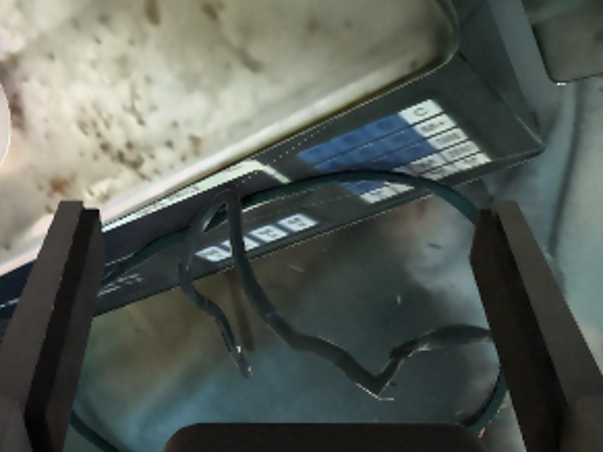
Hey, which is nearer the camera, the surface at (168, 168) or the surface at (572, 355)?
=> the surface at (572, 355)
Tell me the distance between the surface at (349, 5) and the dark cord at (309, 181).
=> 3.7 inches
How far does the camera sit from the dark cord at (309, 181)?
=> 12.0 inches
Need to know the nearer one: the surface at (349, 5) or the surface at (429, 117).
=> the surface at (349, 5)
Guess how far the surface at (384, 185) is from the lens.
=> 12.9 inches
